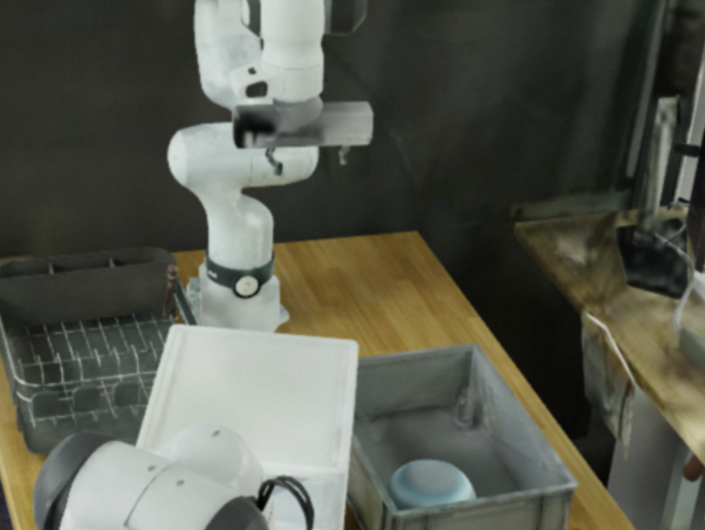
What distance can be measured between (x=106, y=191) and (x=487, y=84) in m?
0.785

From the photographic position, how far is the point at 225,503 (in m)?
1.354

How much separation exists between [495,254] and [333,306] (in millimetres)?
615

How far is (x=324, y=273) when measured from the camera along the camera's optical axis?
3.010 metres

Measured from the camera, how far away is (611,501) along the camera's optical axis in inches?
96.40

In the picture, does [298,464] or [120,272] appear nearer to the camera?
[298,464]

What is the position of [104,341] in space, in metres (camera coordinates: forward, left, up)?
(2.696, 0.424, -0.131)

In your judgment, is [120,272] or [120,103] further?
[120,103]

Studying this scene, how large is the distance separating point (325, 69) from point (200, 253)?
428mm

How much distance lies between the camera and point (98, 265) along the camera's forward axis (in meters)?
2.721

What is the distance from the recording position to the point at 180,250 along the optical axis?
3108 millimetres

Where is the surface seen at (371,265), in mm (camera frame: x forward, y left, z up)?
(3050, -36, -2)

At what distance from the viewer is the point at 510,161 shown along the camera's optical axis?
3.292 meters

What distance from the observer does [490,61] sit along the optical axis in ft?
10.232

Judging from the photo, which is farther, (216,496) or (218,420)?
(218,420)

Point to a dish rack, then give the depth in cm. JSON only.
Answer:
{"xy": [91, 400], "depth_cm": 242.0}

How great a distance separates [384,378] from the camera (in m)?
2.561

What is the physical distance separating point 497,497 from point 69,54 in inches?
45.88
